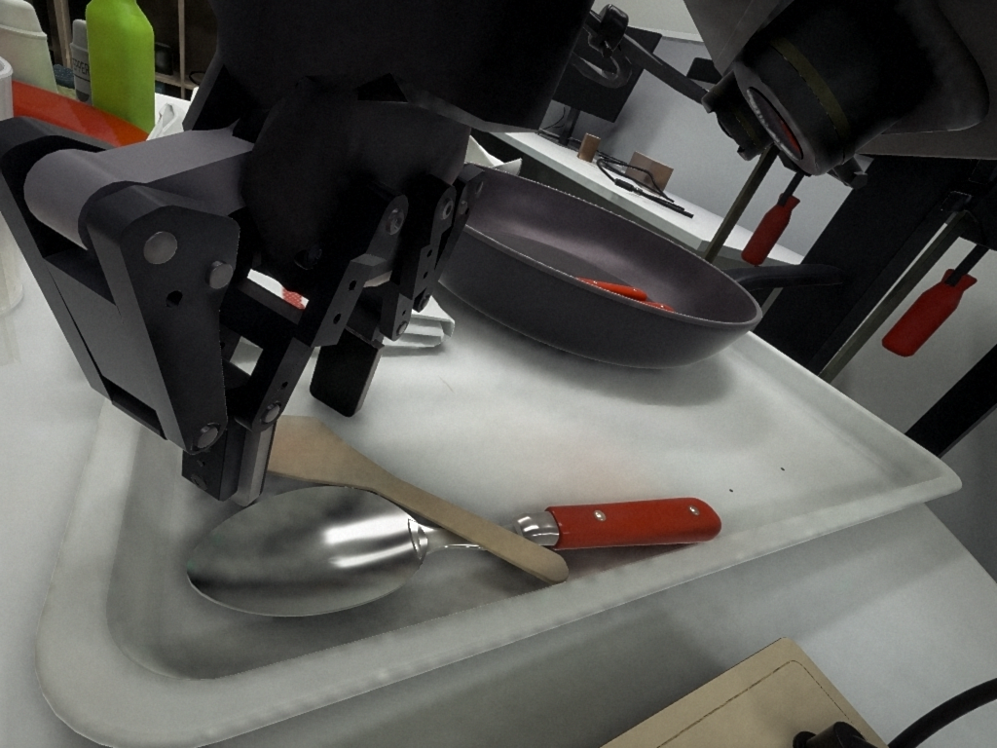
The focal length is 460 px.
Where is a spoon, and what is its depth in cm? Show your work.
Position in the image: (302, 549)
Endpoints: (187, 576), (434, 527)
Span in pixels = √((434 − 187)² + (576 − 527)²) = 252 px
Physical span ≈ 6.7 cm
Depth = focal length × physical span ÷ span in pixels = 460 × 6.7 ÷ 252 = 12.2 cm
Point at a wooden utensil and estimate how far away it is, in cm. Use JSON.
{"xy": [334, 460], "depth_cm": 16.2}
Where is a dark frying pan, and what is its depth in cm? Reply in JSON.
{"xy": [533, 247], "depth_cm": 48.6}
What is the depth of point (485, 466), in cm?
19.2
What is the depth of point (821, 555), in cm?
22.7
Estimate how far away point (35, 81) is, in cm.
35.1
